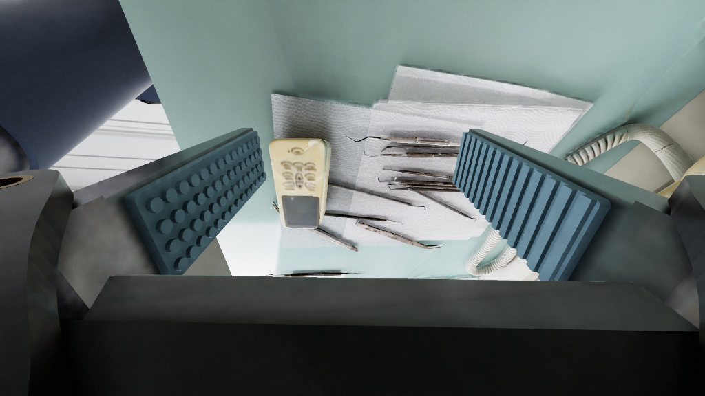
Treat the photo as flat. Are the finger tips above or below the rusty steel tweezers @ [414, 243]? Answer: above
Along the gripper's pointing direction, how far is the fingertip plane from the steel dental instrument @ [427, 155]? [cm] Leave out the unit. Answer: 12.7
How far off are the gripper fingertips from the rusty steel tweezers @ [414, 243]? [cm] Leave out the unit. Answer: 28.8
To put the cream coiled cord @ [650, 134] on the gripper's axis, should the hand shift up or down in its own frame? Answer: down
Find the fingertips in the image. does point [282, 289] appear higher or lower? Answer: lower
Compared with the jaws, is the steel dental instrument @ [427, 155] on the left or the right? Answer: right
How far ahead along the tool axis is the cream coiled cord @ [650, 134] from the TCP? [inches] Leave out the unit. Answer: 5.5
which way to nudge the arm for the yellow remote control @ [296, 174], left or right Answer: left
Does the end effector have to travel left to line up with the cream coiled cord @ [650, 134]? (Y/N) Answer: N
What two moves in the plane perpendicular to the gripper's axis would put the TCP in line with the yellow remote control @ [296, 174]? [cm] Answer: left by 5.7, then down by 5.0
